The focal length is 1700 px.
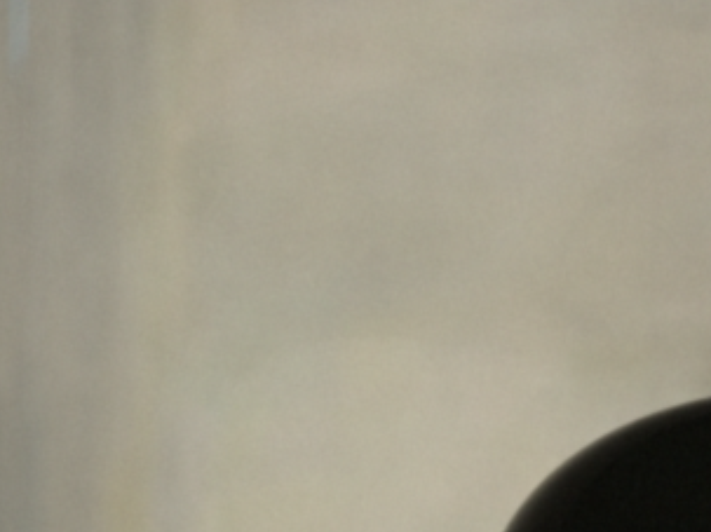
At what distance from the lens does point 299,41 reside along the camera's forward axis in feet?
1.12

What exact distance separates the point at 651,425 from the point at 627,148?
0.17 m

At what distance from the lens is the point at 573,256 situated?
1.086 feet

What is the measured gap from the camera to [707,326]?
324mm

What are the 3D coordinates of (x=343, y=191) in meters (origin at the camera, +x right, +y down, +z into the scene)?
(-0.002, -0.015, 0.345)

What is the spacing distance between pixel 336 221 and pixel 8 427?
80 millimetres

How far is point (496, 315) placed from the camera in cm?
33.9

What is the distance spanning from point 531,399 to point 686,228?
4.7 centimetres

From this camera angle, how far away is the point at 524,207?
33.3 cm

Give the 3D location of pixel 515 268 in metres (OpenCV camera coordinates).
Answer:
(0.032, 0.000, 0.336)

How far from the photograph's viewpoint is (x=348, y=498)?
35.7 centimetres

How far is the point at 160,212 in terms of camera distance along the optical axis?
356 mm

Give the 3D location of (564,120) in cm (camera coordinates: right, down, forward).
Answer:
(4.0, -2.8, 32.7)

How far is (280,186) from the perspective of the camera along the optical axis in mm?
350

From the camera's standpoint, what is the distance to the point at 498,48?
12.94 inches
